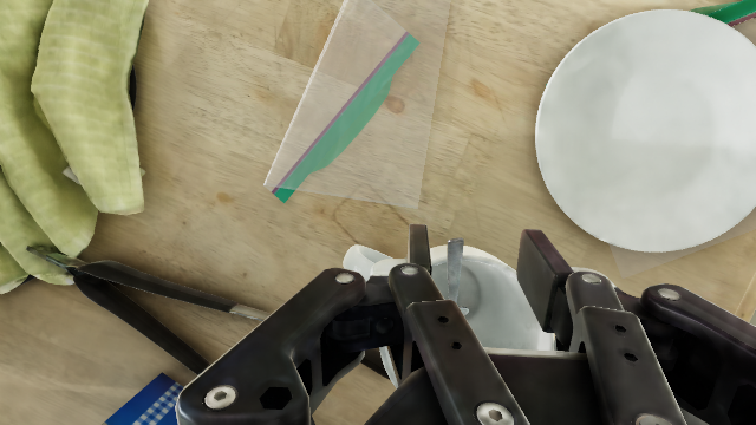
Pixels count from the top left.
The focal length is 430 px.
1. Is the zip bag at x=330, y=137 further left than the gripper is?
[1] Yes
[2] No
1
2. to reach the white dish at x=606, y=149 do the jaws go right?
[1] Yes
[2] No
1
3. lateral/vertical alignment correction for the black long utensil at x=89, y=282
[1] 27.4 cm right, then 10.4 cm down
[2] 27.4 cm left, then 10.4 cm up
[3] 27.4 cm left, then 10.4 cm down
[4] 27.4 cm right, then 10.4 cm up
3
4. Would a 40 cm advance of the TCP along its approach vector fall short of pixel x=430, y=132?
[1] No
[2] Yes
1
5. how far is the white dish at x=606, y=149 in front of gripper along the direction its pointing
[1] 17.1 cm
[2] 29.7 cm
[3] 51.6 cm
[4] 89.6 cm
1
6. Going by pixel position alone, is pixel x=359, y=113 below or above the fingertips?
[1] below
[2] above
2
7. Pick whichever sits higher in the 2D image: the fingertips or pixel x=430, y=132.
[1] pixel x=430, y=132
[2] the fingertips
1
